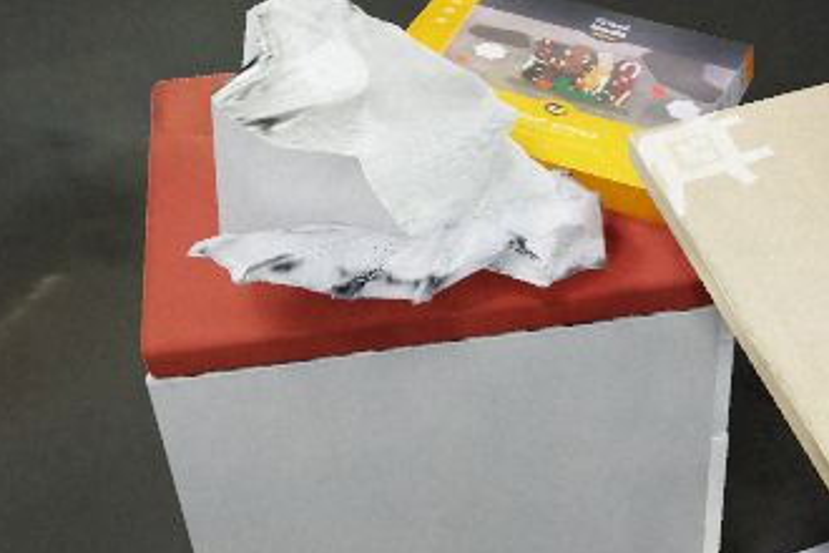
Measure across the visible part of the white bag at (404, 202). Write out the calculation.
Real size ≈ 21.9 cm
Opposite edges: (390, 298), (429, 50)
Apparent size = √((429 - 390)² + (298 - 50)²) = 251 px
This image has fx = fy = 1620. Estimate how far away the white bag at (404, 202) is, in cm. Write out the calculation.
Distance = focal length × real size / apparent size = 1620 × 21.9 / 251 = 141.3 cm
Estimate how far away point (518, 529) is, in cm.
174.1
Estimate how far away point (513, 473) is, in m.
1.677
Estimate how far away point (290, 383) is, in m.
1.521
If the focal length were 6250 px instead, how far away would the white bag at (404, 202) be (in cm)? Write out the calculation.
Distance = focal length × real size / apparent size = 6250 × 21.9 / 251 = 545.3 cm
